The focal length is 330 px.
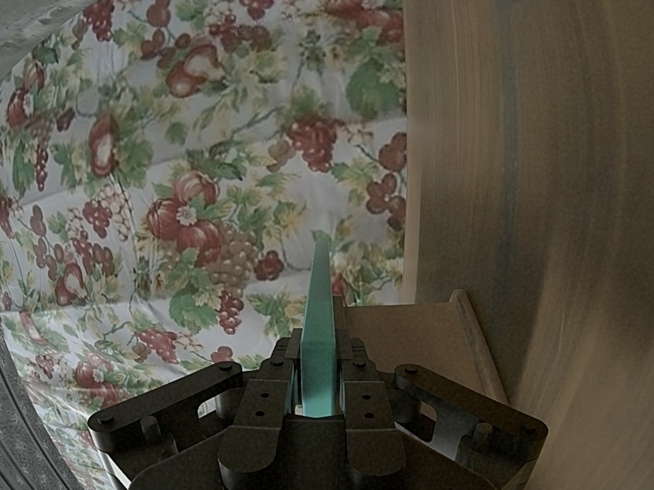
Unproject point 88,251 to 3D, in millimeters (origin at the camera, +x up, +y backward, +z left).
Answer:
(-8, -461, 409)

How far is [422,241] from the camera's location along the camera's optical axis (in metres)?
0.371

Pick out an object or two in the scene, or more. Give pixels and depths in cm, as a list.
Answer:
- coloured craft card pack [317,387]: 12.1 cm

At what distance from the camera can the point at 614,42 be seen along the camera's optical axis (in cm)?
7.9

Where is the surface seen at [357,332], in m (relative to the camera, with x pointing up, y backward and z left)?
(-0.063, -0.231, -0.022)

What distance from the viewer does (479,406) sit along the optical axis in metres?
0.082

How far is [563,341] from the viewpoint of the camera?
0.129 metres

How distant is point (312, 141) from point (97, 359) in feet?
1.918

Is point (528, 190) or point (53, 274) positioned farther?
point (53, 274)

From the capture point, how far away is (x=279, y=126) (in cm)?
41.6

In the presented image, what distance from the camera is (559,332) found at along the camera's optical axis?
0.134 metres

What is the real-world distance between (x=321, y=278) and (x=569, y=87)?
0.175 m

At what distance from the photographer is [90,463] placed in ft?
1.871

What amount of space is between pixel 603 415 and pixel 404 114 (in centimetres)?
42.4

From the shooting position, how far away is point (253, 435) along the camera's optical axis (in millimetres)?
62

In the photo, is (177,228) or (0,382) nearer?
(177,228)

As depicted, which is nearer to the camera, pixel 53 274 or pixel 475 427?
pixel 475 427

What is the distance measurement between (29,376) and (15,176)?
467 millimetres
